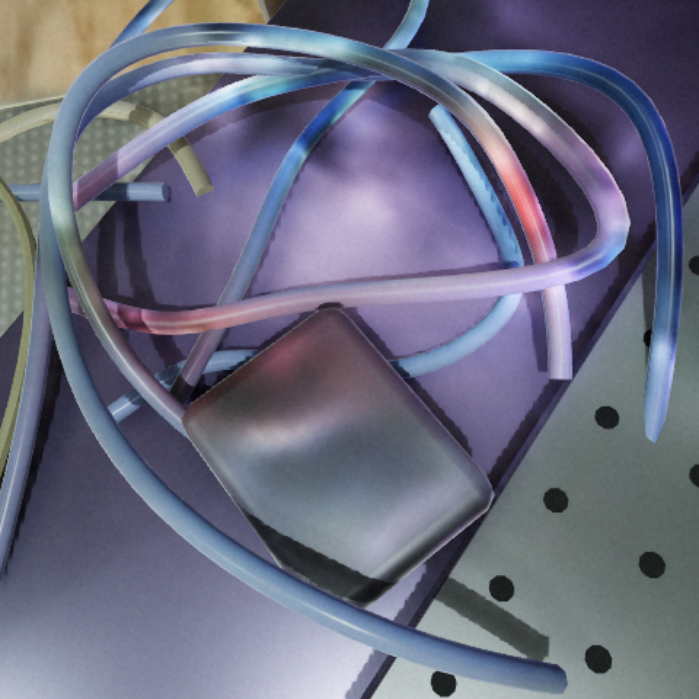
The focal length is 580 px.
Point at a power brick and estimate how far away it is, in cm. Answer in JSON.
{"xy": [302, 439], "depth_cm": 13.6}
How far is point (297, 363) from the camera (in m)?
0.142
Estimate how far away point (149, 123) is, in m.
0.202
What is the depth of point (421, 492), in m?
0.131
